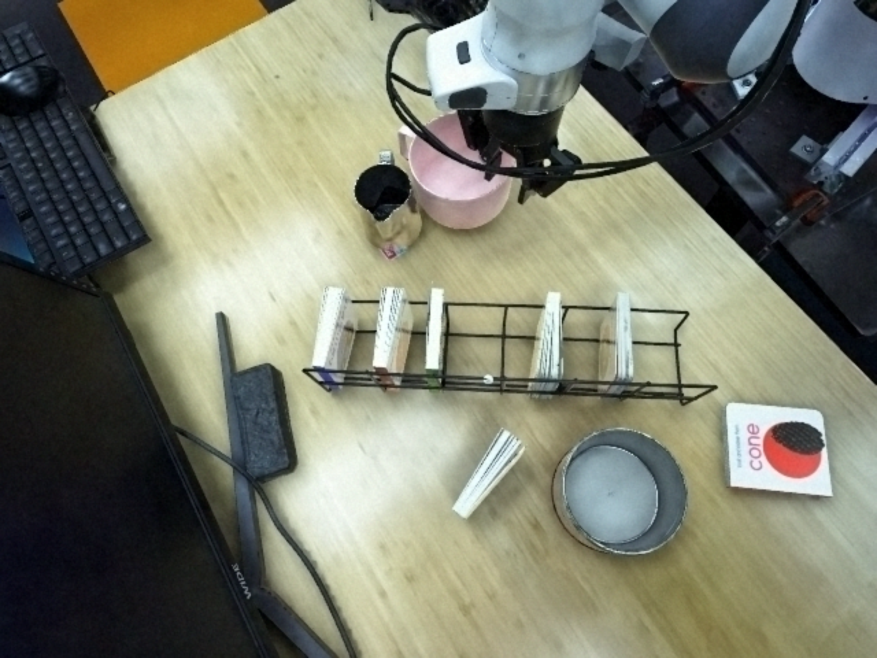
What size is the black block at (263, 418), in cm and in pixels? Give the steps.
Physical size ≈ 12.9 cm
Edges: (254, 366), (274, 479)
Size in the image = √((274 - 254)² + (479 - 366)²) = 115 px
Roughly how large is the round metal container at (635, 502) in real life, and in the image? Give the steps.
Physical size ≈ 12.9 cm
Edges: (550, 492), (687, 492)
Size in the image = 687 - 550 = 137 px
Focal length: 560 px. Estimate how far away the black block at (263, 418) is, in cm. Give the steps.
Distance from the camera = focal length · physical size / size in the image = 560 · 12.9 / 115 = 62.8 cm
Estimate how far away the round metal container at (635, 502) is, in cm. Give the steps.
Distance from the camera = focal length · physical size / size in the image = 560 · 12.9 / 137 = 52.7 cm
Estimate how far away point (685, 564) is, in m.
0.57
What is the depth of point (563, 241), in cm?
70.4
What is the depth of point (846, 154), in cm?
73.1
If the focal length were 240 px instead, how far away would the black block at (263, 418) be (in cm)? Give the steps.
Distance from the camera = focal length · physical size / size in the image = 240 · 12.9 / 115 = 26.9 cm
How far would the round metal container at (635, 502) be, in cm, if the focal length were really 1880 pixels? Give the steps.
Distance from the camera = focal length · physical size / size in the image = 1880 · 12.9 / 137 = 177.0 cm
